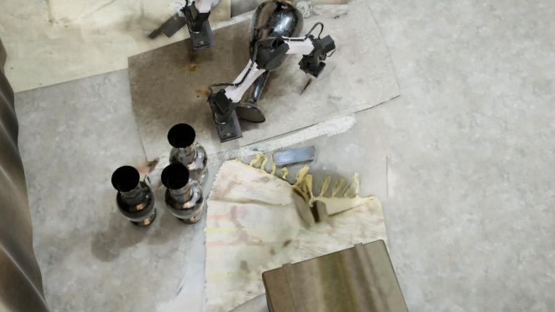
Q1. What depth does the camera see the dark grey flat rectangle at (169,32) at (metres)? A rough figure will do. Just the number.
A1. 4.0

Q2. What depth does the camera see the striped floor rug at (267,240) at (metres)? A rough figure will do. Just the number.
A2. 3.6

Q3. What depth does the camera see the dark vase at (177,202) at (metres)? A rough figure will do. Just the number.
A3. 3.4

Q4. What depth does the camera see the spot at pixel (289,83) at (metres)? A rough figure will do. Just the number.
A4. 3.9

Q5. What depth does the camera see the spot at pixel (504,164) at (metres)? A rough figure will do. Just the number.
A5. 3.7

